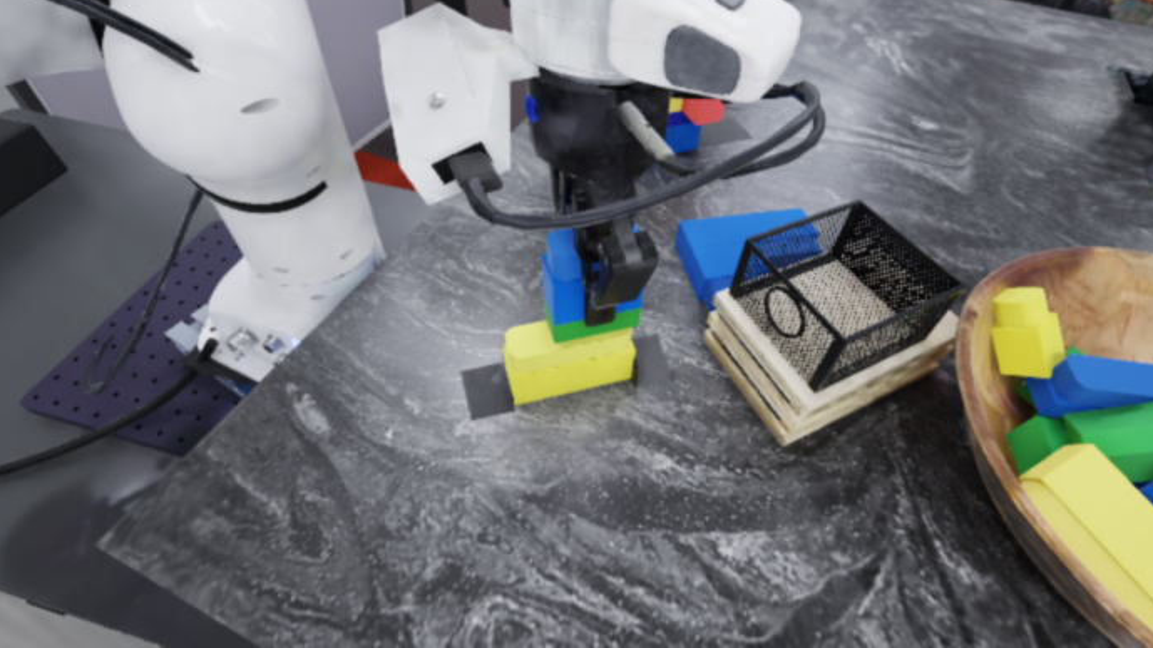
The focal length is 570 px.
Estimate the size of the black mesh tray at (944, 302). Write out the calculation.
Physical size: about 12.5 cm
Edge pixels: (772, 343), (901, 232)
Size in the image = sqrt((901 - 772)^2 + (343 - 232)^2) = 170 px
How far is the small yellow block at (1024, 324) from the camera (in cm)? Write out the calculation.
Physical size: about 6.5 cm
Edge pixels: (1017, 288), (1034, 376)
Size in the image = sqrt((1034 - 1017)^2 + (376 - 288)^2) = 90 px
Depth = focal length * physical size / size in the image = 570 * 6.5 / 90 = 41.2 cm
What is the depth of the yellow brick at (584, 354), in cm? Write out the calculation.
Physical size: about 9.8 cm
Edge pixels: (505, 370), (633, 345)
Size in the image = sqrt((633 - 505)^2 + (370 - 345)^2) = 130 px
Depth = focal length * physical size / size in the image = 570 * 9.8 / 130 = 43.0 cm
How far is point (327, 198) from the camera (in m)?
0.434
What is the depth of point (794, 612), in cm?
35.0
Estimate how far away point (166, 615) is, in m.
0.491
